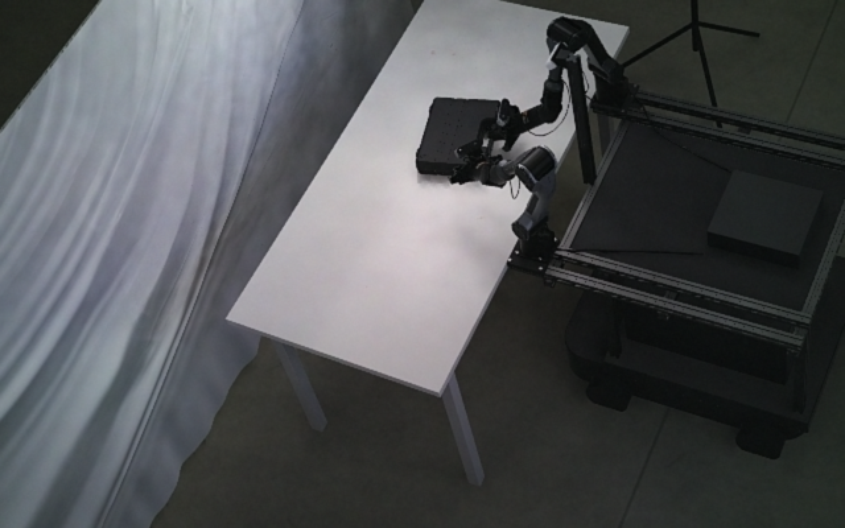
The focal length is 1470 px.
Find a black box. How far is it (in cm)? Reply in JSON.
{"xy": [770, 219], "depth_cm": 402.1}
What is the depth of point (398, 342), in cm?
404.5
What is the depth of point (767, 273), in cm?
400.6
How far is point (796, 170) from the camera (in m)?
4.184
